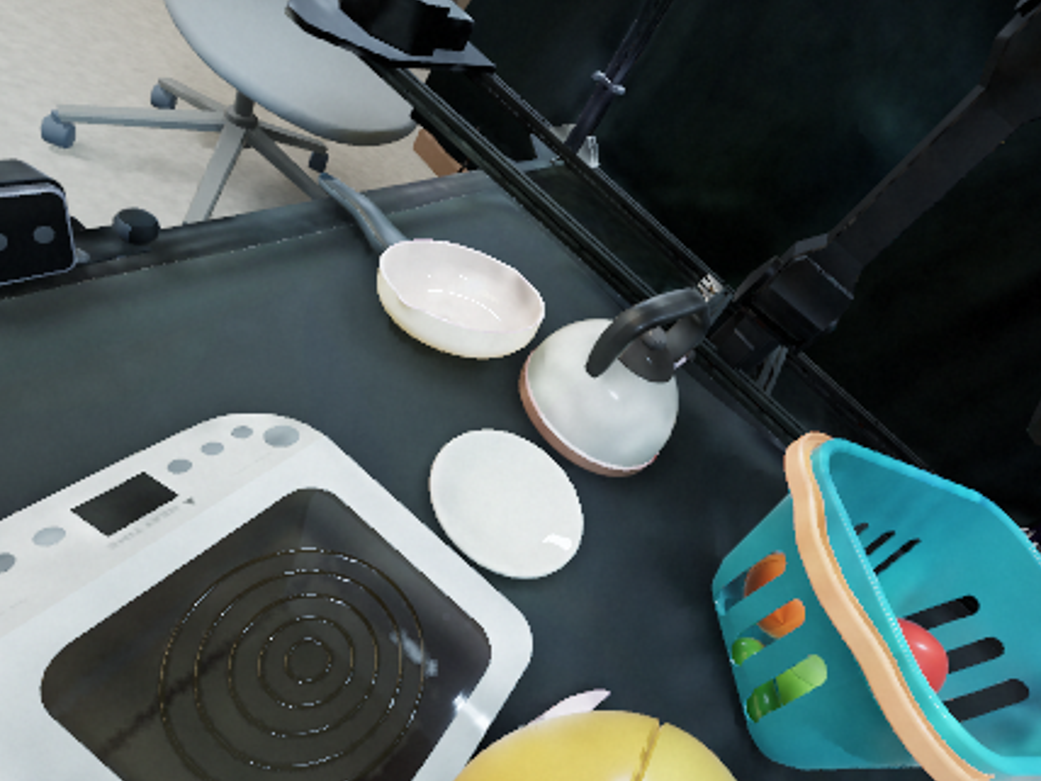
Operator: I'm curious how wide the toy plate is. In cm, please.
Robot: Somewhere near 9.8 cm.
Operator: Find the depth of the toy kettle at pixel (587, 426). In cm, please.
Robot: Estimated at 39.0 cm.
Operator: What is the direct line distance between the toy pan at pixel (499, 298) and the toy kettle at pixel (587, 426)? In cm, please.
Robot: Around 13.6 cm, point to point.
